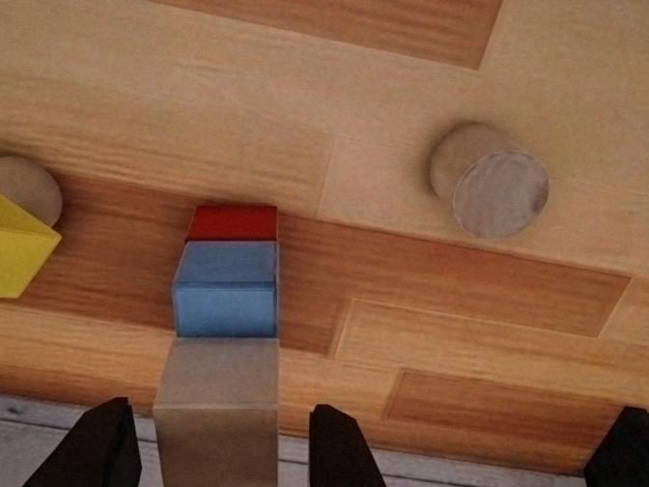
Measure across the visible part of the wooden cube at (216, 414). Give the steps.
Actual size ≈ 2.9 cm
Edge pixels: (153, 414), (279, 414)
Apparent size = 279 − 153 = 126 px
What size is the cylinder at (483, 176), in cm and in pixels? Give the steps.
Actual size ≈ 4.0 cm
Edge pixels: (445, 138), (531, 224)
Apparent size = √((531 − 445)² + (224 − 138)²) = 122 px
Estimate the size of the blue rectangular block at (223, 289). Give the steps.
Actual size ≈ 2.8 cm
Edge pixels: (172, 289), (278, 289)
Apparent size = 278 − 172 = 106 px
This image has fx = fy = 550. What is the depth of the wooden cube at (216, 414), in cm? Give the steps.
Distance from the camera = focal length × actual size / apparent size = 550 × 2.9 / 126 = 12.7 cm
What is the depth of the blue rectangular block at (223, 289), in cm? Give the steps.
Distance from the camera = focal length × actual size / apparent size = 550 × 2.8 / 106 = 14.5 cm
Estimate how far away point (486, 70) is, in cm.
17.5
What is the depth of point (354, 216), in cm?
20.0
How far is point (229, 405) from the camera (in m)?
0.129
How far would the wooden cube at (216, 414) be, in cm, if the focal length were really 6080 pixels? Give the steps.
Distance from the camera = focal length × actual size / apparent size = 6080 × 2.9 / 126 = 139.9 cm
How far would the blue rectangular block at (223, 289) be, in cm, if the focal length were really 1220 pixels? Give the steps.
Distance from the camera = focal length × actual size / apparent size = 1220 × 2.8 / 106 = 32.2 cm
